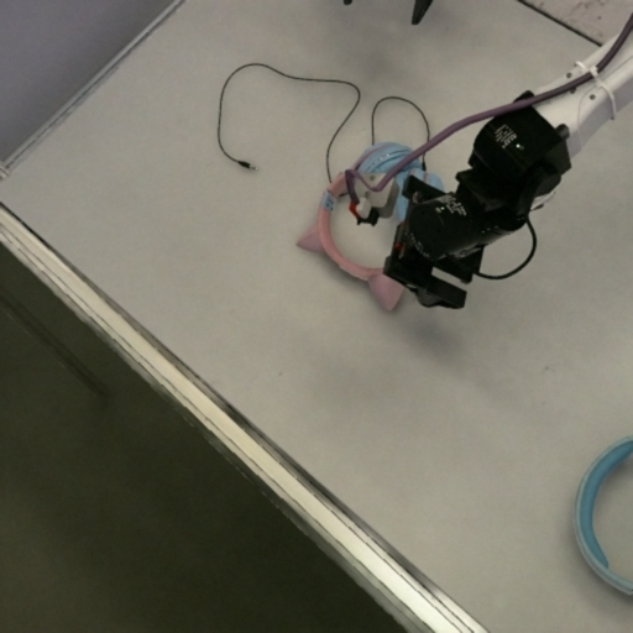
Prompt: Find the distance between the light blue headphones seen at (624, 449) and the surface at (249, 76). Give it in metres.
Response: 0.8 metres.

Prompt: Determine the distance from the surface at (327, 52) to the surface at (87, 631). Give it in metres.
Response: 1.2 metres.

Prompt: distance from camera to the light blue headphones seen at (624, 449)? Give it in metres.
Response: 1.2 metres.

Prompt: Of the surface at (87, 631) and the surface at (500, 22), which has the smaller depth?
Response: The surface at (500, 22).

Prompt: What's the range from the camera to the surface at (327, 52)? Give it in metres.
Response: 1.7 metres.

